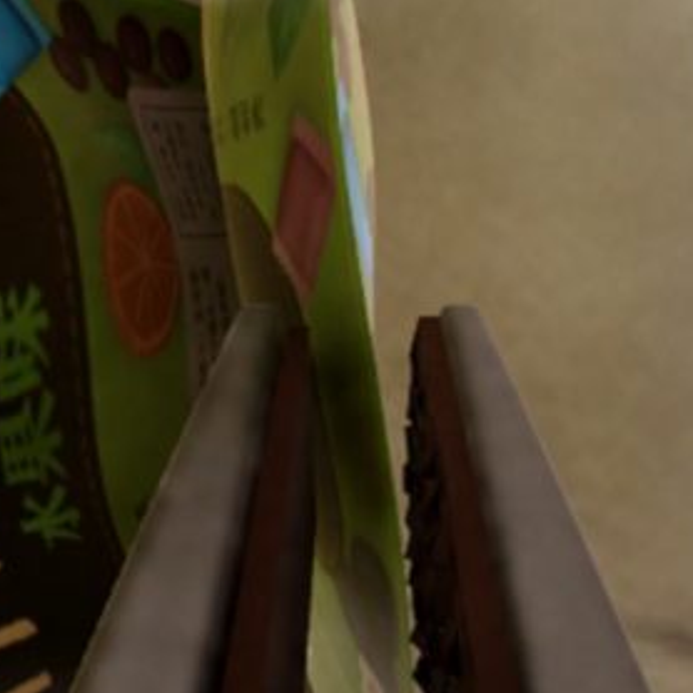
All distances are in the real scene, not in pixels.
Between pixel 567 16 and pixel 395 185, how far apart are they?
0.170ft

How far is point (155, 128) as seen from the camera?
113 mm

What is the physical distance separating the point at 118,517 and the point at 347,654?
36 mm

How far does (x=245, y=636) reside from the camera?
0.04 metres

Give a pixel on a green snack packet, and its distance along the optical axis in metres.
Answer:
(277, 108), 0.072 metres

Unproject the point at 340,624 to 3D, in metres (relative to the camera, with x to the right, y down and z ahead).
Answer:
(-0.001, 0.036, 0.094)

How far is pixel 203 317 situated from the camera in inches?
4.69

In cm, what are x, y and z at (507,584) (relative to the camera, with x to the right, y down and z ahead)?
(0.9, 1.3, 3.9)

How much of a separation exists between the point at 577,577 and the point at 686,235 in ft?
0.27

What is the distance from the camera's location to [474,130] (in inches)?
5.20

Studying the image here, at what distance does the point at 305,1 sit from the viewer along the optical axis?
65 millimetres

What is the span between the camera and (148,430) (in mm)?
105

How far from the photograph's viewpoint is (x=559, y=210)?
122mm

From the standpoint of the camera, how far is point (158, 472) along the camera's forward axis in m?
0.11
